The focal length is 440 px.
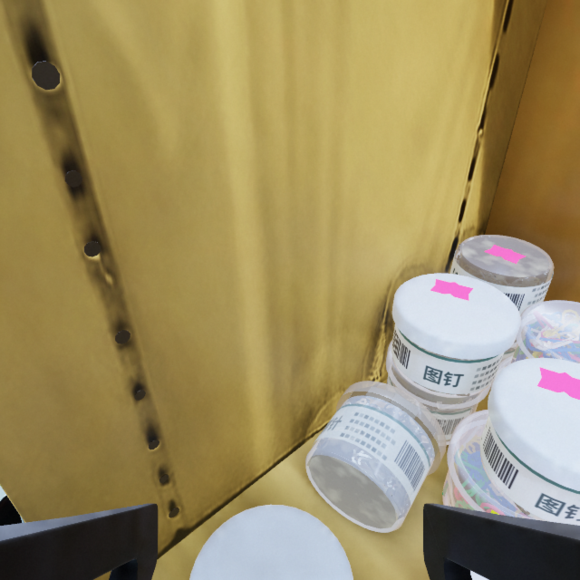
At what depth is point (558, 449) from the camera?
148mm

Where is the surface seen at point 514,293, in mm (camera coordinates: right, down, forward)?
(119, 2, 232)

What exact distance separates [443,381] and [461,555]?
0.408 ft

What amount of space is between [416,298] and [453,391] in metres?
0.05

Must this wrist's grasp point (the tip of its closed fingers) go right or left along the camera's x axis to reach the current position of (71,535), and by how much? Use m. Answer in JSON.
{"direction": "left", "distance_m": 0.035}

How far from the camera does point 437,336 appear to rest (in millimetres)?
191

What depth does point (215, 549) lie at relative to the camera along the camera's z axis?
16.1cm

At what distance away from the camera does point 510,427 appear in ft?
0.52

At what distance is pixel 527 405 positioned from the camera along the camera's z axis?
0.16 meters

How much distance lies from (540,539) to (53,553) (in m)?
0.07

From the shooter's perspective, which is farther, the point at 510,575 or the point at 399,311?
the point at 399,311

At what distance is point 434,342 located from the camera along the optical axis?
192mm

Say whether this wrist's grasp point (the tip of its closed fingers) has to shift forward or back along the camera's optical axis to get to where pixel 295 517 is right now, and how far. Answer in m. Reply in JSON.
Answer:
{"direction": "forward", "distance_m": 0.060}

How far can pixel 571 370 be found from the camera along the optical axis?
17.9 cm

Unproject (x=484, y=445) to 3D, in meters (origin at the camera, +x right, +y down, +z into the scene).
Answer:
(0.081, 0.064, 0.182)

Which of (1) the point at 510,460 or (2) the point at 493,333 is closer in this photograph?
(1) the point at 510,460

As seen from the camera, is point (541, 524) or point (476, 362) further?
point (476, 362)

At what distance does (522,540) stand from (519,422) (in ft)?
0.34

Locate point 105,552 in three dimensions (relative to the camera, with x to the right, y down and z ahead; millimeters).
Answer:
(-34, 48, 80)

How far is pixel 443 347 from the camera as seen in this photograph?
0.19 m

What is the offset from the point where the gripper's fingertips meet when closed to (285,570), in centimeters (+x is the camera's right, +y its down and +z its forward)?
(-0.2, 3.9, 4.5)

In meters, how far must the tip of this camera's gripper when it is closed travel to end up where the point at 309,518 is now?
0.07

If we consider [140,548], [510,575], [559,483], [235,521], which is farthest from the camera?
[235,521]

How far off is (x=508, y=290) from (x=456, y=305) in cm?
4.4

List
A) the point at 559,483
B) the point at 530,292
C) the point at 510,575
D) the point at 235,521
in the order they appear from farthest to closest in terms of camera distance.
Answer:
the point at 530,292 → the point at 235,521 → the point at 559,483 → the point at 510,575

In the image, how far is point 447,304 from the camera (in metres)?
0.21

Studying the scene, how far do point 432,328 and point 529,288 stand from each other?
7.5 centimetres
